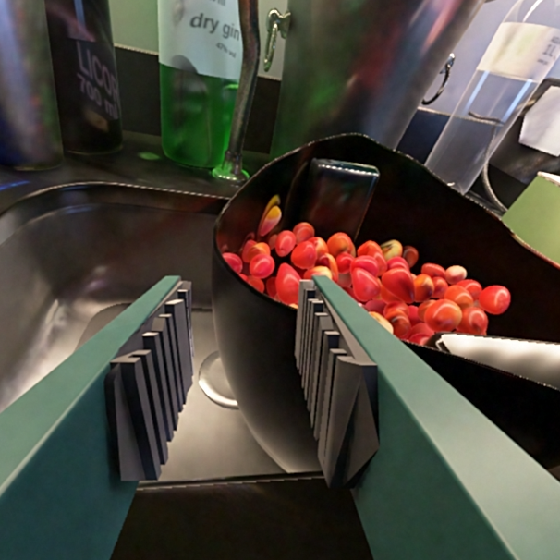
In this photo, of the metal ice bucket @ (352, 38) and the clear water bottle @ (463, 142), the one closer to the camera is the metal ice bucket.
Between point (362, 72) and the tap @ (226, 173), the more distant from the lens is the tap @ (226, 173).
From where the picture was taken, point (267, 330) is about 5in away.
The distance from the camera to point (512, 423) is 4in.
The depth of point (39, 339) is 10in.
Of point (250, 123) and point (295, 174), nearest the camera position is point (295, 174).
Measured in 3D, the distance from point (250, 123) to the metal ice bucket @ (352, 38) is 9in.
The image puts point (10, 251) at a depth of 9in.
